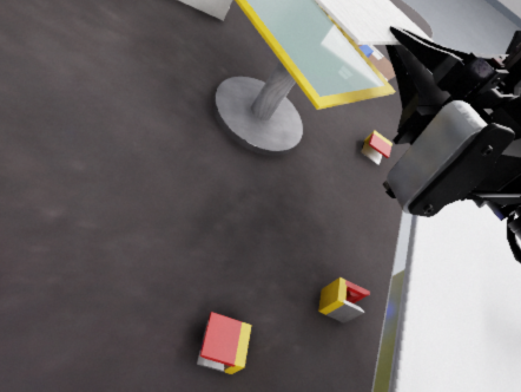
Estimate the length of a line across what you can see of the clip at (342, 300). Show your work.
Actual span ≈ 3.5 cm
Opposite edges: (322, 291), (364, 310)
Span in the image = √((364 − 322)² + (310 − 291)²) = 46 px
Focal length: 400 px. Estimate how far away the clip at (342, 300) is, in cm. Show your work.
Distance = focal length × actual span / span in the image = 400 × 3.5 / 46 = 30.4 cm
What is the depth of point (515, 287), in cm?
43.1
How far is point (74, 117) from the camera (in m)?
0.30
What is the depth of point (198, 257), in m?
0.29
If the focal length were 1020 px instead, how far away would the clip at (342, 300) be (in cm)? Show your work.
Distance = focal length × actual span / span in the image = 1020 × 3.5 / 46 = 77.6 cm
